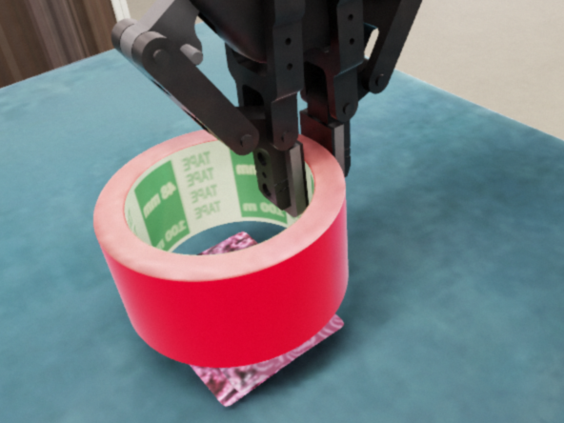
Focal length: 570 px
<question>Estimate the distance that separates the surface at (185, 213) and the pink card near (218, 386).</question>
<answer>8.2 cm.</answer>
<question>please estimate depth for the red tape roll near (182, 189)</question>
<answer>26.3 cm.</answer>
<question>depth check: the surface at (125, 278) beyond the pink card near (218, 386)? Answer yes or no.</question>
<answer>No.</answer>
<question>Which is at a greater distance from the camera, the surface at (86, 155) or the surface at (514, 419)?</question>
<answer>The surface at (86, 155).</answer>
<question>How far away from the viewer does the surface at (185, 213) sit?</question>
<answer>27.0 cm.</answer>
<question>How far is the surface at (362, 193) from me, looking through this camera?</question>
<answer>33.4 cm.</answer>
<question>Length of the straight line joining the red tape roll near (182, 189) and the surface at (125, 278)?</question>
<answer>7.0 cm.</answer>
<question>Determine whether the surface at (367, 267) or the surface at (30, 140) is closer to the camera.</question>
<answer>The surface at (367, 267).</answer>
